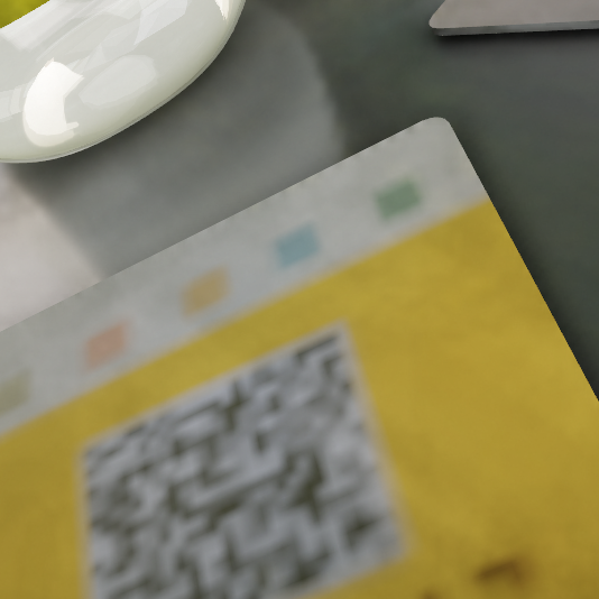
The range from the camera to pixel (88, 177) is 0.172 meters.
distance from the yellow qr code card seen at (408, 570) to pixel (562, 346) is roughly 0.028 meters
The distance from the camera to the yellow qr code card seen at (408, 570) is 0.098 meters.
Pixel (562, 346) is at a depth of 0.108 meters.
